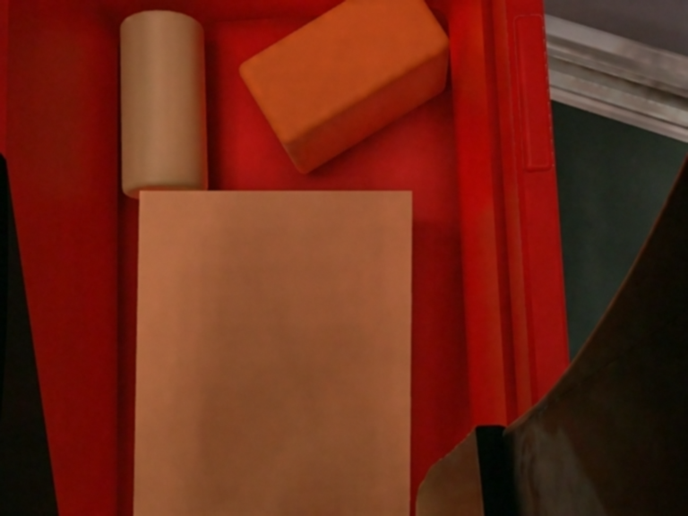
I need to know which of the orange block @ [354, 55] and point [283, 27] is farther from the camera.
point [283, 27]
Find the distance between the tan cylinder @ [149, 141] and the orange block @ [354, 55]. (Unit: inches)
2.1 in
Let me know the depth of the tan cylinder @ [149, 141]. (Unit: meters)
0.193 m
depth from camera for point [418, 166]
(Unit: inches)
8.1 in
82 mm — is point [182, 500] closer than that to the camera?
no
